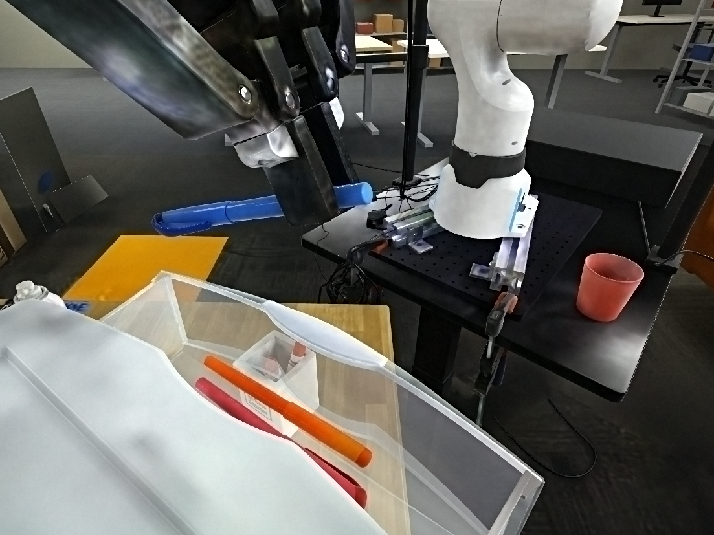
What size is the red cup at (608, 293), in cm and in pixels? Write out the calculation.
Real size ≈ 10.3 cm
Edges: (603, 321), (617, 255)
Size in pixels = sqrt((617 - 603)^2 + (321 - 255)^2) = 67 px
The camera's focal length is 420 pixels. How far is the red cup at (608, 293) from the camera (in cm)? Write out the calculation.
Distance from the camera = focal length * real size / size in pixels = 420 * 10.3 / 67 = 64.6 cm
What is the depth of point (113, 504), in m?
0.143
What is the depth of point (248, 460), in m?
0.150
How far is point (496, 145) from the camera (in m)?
0.631
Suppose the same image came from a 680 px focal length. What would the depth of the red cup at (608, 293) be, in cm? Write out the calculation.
Distance from the camera = focal length * real size / size in pixels = 680 * 10.3 / 67 = 104.5 cm
